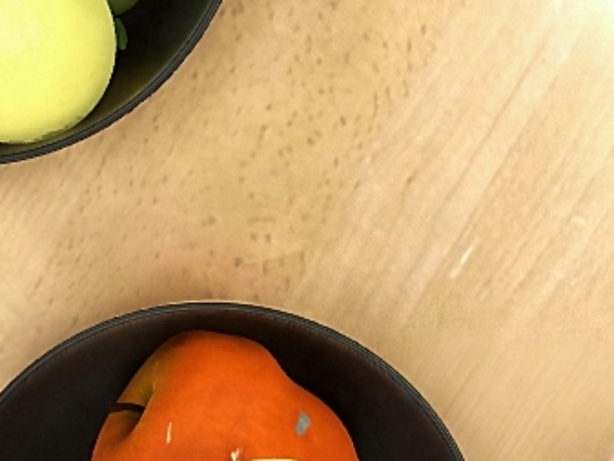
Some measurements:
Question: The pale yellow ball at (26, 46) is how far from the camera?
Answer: 20.6 cm

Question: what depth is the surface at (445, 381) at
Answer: 30.2 cm

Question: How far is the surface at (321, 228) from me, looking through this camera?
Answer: 29.5 cm

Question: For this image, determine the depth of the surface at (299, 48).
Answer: 28.9 cm

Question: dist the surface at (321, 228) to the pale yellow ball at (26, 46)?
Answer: 12.8 cm

